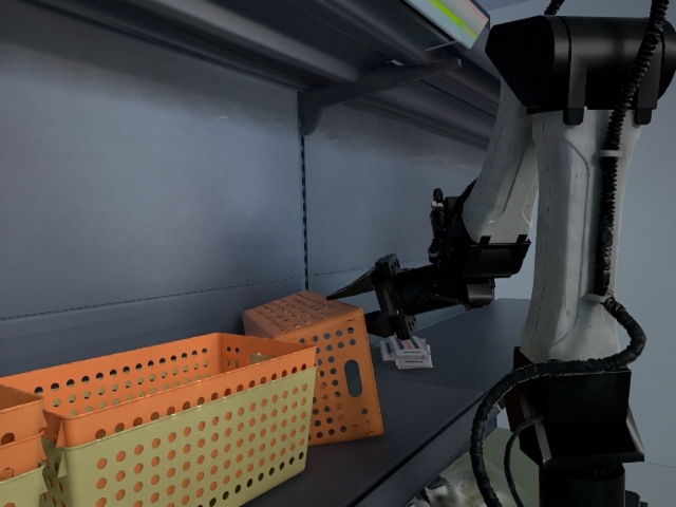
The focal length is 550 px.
sensor-to-surface at column 522, row 175 distance: 511mm.
depth separation the surface at column 589, row 120 to the orange basket @ column 369, row 395: 305mm.
the flat striped rectangle @ column 408, row 349 → the orange basket @ column 369, row 395 length: 367mm.
the pale yellow basket @ column 81, row 486 to the surface at column 199, row 377 dist: 282mm.
